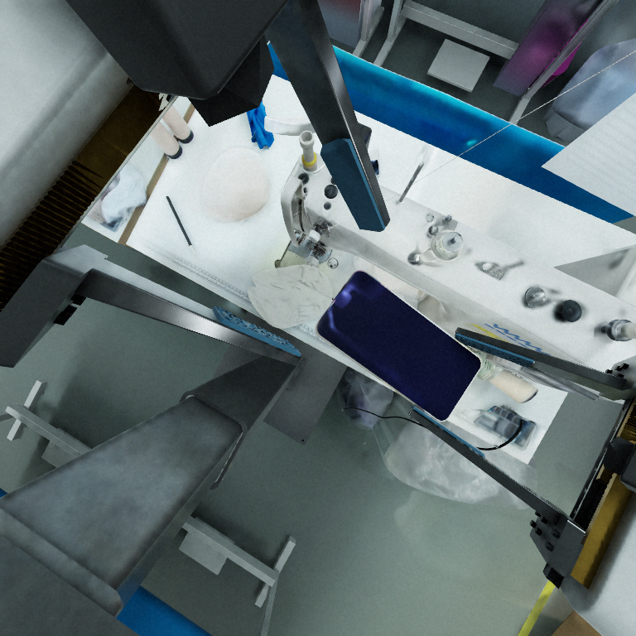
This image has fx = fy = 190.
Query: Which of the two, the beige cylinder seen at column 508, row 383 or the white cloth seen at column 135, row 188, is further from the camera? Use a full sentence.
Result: Ranking the beige cylinder seen at column 508, row 383 and the white cloth seen at column 135, row 188 by depth, the farther comes out as the white cloth.
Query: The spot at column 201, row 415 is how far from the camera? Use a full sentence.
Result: In camera coordinates, the spot at column 201, row 415 has a depth of 32.0 cm.
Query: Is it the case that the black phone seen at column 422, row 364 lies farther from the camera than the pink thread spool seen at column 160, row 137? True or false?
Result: false
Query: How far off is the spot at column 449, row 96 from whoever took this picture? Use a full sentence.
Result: The distance from the camera to the spot at column 449, row 96 is 43.1 cm.
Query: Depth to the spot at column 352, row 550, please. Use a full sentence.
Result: Measured from the camera, the spot at column 352, row 550 is 116.8 cm away.
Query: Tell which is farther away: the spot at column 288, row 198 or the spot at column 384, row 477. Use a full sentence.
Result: When the spot at column 288, row 198 and the spot at column 384, row 477 are compared by camera distance, the farther is the spot at column 384, row 477.
